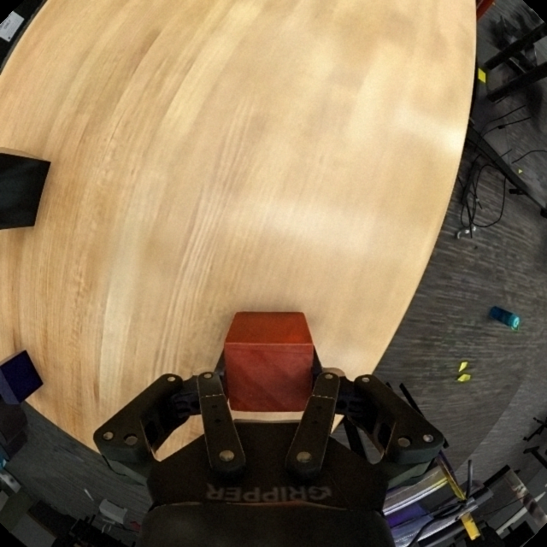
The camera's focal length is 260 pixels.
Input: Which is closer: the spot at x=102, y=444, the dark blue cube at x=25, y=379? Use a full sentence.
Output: The spot at x=102, y=444 and the dark blue cube at x=25, y=379 differ in depth, and the closer of them is the spot at x=102, y=444.
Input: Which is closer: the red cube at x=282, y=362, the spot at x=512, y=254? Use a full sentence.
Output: The red cube at x=282, y=362 and the spot at x=512, y=254 differ in depth, and the closer of them is the red cube at x=282, y=362.
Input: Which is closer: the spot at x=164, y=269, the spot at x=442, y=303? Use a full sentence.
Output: The spot at x=164, y=269 and the spot at x=442, y=303 differ in depth, and the closer of them is the spot at x=164, y=269.
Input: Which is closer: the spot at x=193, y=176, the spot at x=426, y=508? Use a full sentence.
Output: The spot at x=193, y=176 and the spot at x=426, y=508 differ in depth, and the closer of them is the spot at x=193, y=176.
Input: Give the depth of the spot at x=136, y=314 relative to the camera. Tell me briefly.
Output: Measured from the camera, the spot at x=136, y=314 is 18.7cm away.
